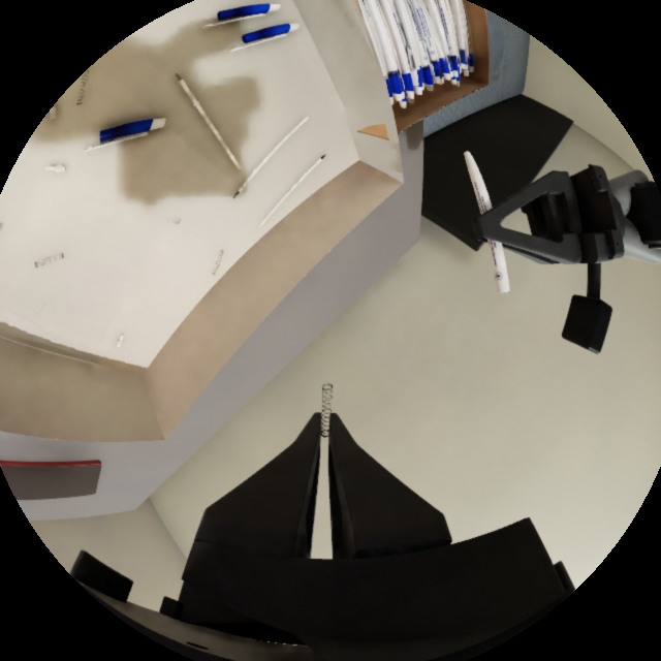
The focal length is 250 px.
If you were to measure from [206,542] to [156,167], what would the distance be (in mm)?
217

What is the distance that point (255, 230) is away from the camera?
0.783ft

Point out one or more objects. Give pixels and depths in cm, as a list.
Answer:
- dark rectangular slab (92, 468): 24.0 cm
- white pen barrel (495, 248): 13.5 cm
- finished pen (400, 61): 12.3 cm

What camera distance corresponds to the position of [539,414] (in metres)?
0.411

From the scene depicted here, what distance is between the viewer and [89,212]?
10.4 centimetres

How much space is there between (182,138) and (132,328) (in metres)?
0.190

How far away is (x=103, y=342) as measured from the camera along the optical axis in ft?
0.588

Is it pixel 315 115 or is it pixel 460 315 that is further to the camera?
pixel 460 315

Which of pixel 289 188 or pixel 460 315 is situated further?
pixel 460 315

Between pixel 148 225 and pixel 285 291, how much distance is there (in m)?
0.140

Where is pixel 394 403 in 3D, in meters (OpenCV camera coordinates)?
(0.143, 0.164, 0.525)

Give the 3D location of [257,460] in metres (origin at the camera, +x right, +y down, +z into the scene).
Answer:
(-0.191, 0.340, 0.566)

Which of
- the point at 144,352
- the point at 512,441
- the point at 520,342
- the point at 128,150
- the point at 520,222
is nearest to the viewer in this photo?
the point at 128,150

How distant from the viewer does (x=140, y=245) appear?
158 mm

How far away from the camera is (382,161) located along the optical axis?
221 mm

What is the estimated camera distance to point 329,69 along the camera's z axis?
133mm

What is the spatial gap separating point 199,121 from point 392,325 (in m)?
0.543

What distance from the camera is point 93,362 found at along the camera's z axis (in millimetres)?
178
